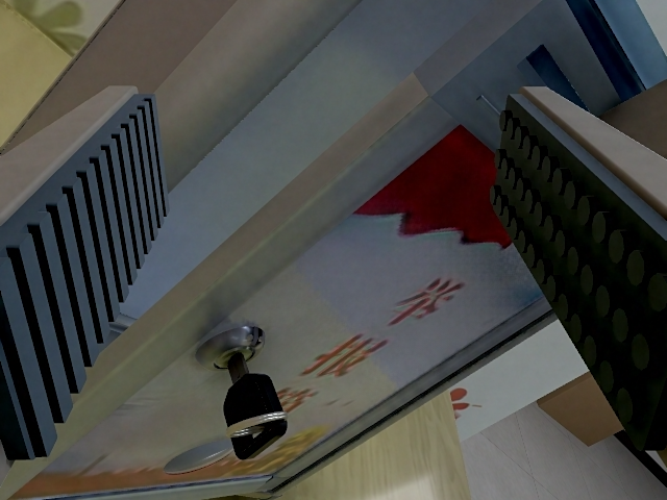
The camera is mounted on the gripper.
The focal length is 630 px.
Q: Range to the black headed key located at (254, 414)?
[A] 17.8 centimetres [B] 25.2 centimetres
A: [A]
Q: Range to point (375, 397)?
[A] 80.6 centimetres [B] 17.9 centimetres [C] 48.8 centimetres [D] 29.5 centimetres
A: [D]
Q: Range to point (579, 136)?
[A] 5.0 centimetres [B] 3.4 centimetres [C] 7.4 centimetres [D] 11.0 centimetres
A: [C]
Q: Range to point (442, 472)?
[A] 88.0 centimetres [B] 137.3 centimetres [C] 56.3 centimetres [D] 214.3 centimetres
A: [C]
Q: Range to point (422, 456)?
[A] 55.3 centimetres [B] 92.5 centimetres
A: [A]
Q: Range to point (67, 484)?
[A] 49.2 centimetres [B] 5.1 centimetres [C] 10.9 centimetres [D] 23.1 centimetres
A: [D]
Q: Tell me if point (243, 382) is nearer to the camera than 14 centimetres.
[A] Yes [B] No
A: [B]
